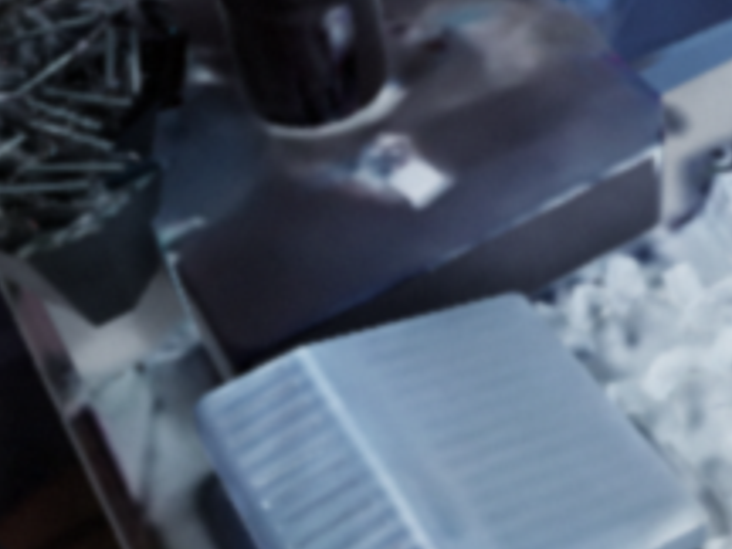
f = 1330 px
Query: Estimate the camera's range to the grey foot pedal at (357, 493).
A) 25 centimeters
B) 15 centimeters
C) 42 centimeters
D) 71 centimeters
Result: A
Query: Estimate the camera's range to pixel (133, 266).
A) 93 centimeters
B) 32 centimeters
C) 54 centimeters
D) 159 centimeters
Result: B
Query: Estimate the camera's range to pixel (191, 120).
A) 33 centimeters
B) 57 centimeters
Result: A
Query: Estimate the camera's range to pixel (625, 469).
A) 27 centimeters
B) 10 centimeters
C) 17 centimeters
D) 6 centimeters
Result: A
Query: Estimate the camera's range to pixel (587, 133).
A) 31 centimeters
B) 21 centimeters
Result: A
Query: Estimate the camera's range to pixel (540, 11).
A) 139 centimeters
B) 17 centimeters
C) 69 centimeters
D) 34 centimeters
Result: D
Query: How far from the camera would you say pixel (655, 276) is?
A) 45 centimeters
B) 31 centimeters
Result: B
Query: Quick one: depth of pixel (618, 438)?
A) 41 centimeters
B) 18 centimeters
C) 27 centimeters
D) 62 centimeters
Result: C
